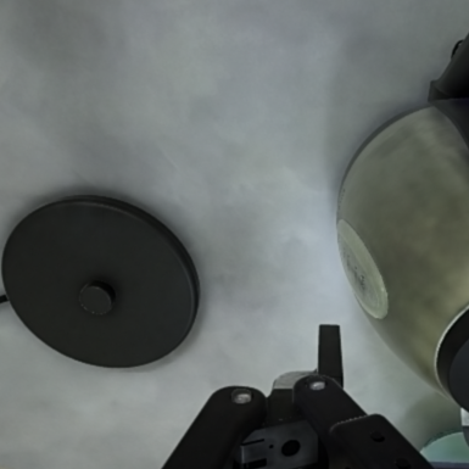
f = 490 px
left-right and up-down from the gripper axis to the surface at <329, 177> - left by 3.6 cm, then up by 2.8 cm
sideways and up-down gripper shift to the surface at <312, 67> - left by 4.9 cm, then up by 10.4 cm
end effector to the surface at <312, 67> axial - 21.7 cm
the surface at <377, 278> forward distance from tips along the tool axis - 8.9 cm
